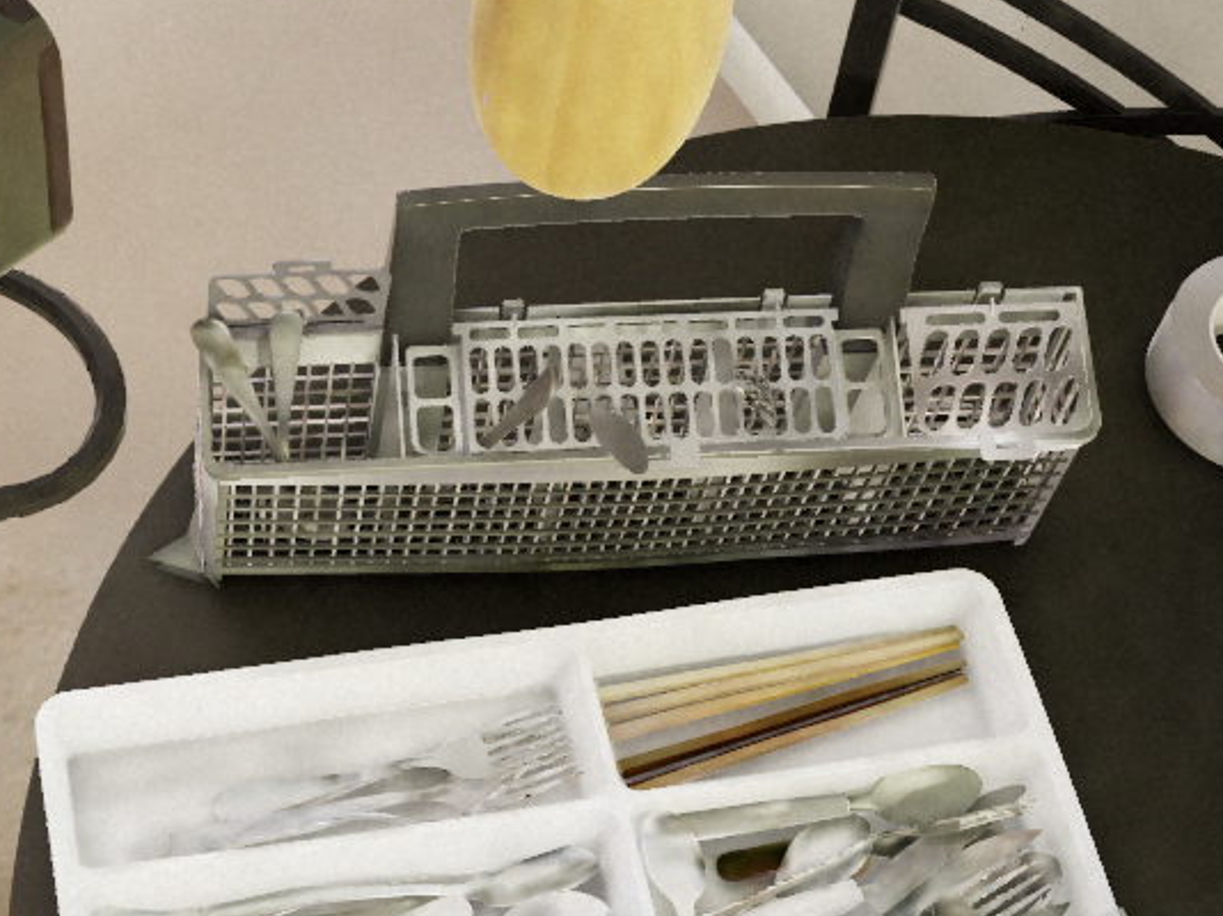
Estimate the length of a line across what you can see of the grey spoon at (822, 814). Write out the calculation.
Physical size ≈ 14.8 cm
Edges: (696, 839), (982, 784)
Size in pixels = sqrt((982 - 696)^2 + (839 - 784)^2) = 291 px
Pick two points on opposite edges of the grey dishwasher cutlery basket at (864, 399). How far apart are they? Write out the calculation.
Physical size ≈ 46.1 cm
Edges: (197, 392), (1089, 349)
Size in pixels = sqrt((1089 - 197)^2 + (392 - 349)^2) = 893 px
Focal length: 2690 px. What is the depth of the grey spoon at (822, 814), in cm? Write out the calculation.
Depth = focal length * physical size / size in pixels = 2690 * 14.8 / 291 = 136.8 cm
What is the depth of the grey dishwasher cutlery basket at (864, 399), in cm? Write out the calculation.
Depth = focal length * physical size / size in pixels = 2690 * 46.1 / 893 = 138.9 cm
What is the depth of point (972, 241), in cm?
157.6
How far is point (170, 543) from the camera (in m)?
1.45
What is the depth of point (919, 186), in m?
1.29
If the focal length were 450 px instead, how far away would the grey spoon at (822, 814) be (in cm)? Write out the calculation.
Depth = focal length * physical size / size in pixels = 450 * 14.8 / 291 = 22.9 cm
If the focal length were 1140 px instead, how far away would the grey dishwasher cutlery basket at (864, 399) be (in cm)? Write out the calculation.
Depth = focal length * physical size / size in pixels = 1140 * 46.1 / 893 = 58.9 cm
